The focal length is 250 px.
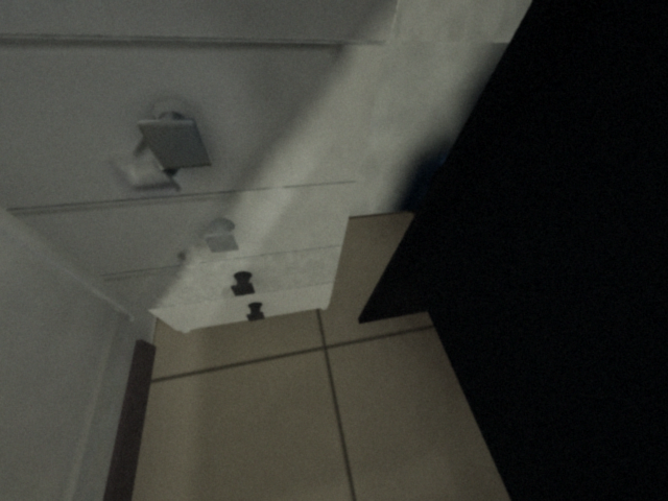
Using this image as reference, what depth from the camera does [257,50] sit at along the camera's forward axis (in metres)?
0.19

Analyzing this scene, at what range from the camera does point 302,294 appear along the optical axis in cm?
58.5

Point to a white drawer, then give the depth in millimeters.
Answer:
[206,216], 316 millimeters

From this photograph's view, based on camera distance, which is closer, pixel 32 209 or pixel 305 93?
pixel 305 93

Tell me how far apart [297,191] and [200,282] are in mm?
269

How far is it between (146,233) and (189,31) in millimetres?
244

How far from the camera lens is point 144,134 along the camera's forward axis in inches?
7.26

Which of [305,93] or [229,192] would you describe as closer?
[305,93]

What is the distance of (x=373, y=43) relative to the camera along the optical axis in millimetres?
208

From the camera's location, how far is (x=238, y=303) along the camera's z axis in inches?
21.54

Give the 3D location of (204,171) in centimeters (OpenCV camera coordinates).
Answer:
(-14.3, -8.6, 26.3)

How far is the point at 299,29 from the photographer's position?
0.609 feet

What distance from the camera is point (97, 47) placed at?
165mm

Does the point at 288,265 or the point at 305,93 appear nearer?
the point at 305,93

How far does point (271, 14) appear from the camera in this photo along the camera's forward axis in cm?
17.5

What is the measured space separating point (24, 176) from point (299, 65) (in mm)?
279

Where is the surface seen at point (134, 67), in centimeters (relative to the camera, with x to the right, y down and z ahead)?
(-15.1, -13.8, 17.9)

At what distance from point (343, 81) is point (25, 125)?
26.7cm
